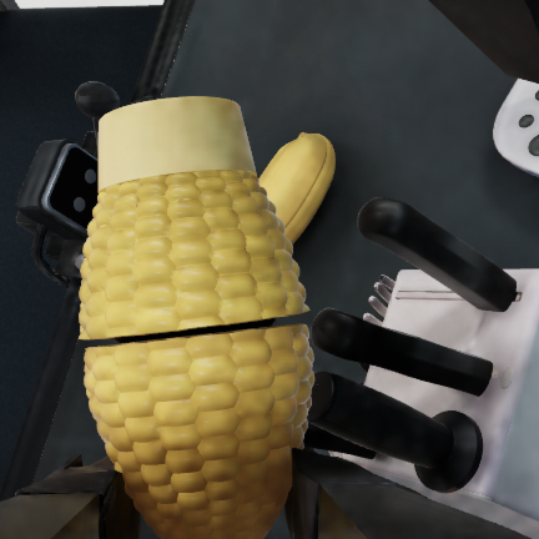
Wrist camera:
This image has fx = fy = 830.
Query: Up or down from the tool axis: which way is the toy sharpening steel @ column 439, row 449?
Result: down
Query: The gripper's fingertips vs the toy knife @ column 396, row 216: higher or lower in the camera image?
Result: lower
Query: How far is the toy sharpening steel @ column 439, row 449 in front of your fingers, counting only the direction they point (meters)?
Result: 0.067 m
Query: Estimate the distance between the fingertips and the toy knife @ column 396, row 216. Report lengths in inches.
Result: 3.9 in
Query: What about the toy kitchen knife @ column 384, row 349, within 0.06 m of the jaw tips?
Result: no
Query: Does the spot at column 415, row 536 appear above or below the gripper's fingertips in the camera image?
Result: below
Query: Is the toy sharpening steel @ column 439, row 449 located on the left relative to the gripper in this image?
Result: no
